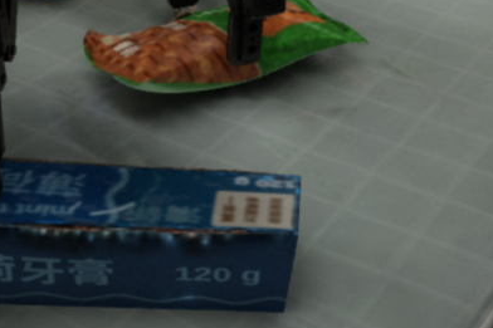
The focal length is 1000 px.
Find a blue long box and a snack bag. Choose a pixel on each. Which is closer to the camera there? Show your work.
Blue long box: at (165, 210), depth: about 48.6 cm
Snack bag: at (204, 64), depth: about 64.9 cm
Compare the depths: 48.6 < 64.9
Answer: blue long box
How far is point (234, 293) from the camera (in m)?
0.495
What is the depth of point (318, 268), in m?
0.536
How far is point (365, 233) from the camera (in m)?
0.565
